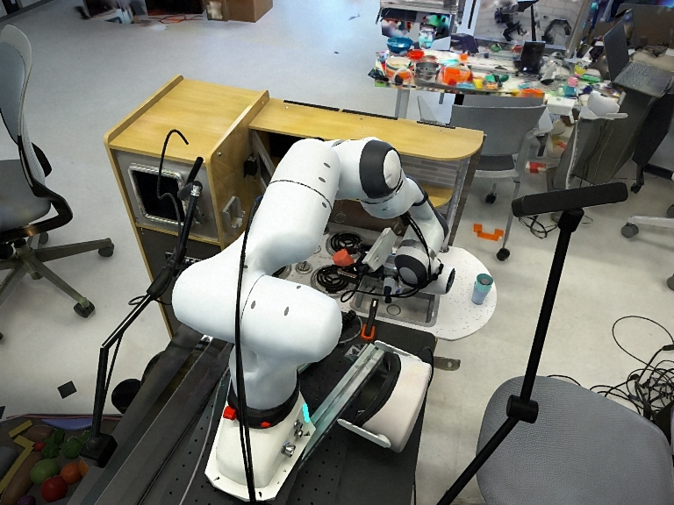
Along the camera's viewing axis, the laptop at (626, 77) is 2.44 m out.
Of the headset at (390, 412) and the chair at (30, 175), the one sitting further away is the chair.
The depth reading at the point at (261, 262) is 0.71 m.
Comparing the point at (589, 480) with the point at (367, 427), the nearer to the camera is the point at (367, 427).
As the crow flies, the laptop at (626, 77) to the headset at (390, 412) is 2.39 m.
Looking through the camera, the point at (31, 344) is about 1.93 m away.
